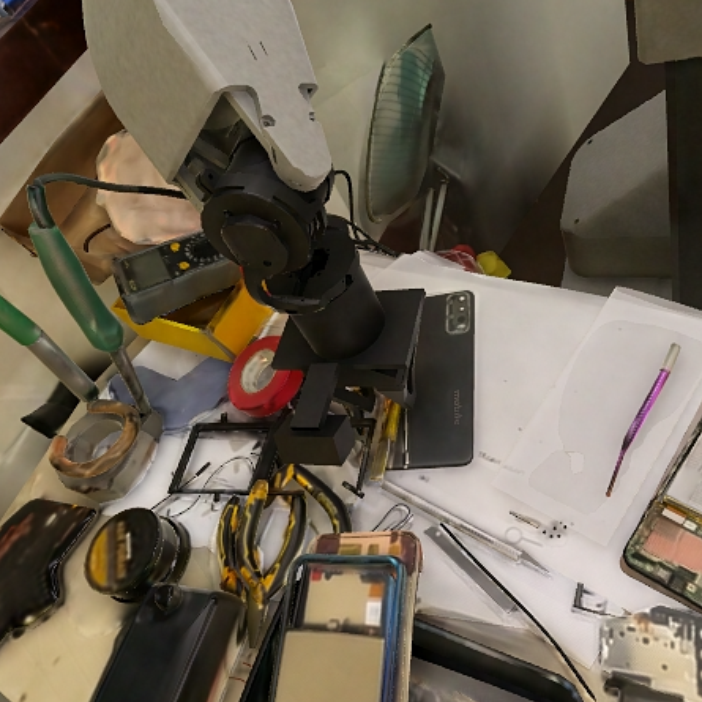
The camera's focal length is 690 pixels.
1. Depth to the yellow black handled pliers located at (328, 499), please.
Options: 98.3 centimeters | 52.9 centimeters | 28.5 centimeters
52.9 centimeters
2. Quick one: the black phone back cover located at (450, 327) or the translucent plastic sheet located at (581, 436), which is farther out from the camera?
Options: the black phone back cover | the translucent plastic sheet
the black phone back cover
3. How far is pixel (369, 341) from where the picture was taken?
Options: 30.0 centimeters | 46.3 centimeters
46.3 centimeters
4. Is pixel (316, 606) out past 20 centimeters from the camera?
Options: Yes | No
Yes
5. distance camera pixel (78, 144)
Options: 36.0 centimeters | 130.9 centimeters | 249.5 centimeters | 68.7 centimeters
68.7 centimeters
6. Judge whether pixel (317, 264) lies more than 90 centimeters away from the camera.
Options: Yes | No
No
7. What's the camera depth reading for pixel (298, 377)?
Options: 121.5 centimeters | 59.7 centimeters
59.7 centimeters
